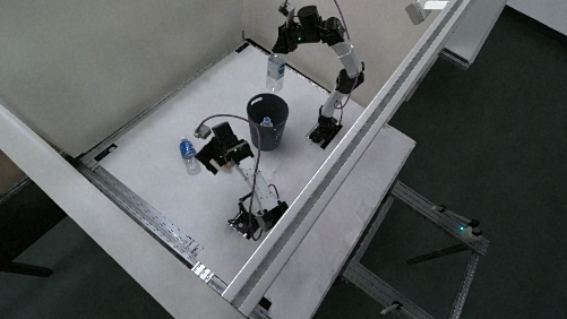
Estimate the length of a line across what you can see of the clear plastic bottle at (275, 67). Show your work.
Real size ≈ 16.8 cm
Edges: (274, 92), (276, 53)
Size in pixels = √((276 − 274)² + (92 − 53)²) = 39 px
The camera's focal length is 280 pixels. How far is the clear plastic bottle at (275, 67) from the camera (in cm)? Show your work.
Depth = focal length × real size / size in pixels = 280 × 16.8 / 39 = 120.6 cm
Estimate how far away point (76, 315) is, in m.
1.64
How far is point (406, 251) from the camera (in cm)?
209.5
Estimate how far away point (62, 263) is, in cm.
174.9
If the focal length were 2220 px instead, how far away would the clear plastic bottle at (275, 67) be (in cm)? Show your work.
Depth = focal length × real size / size in pixels = 2220 × 16.8 / 39 = 956.3 cm
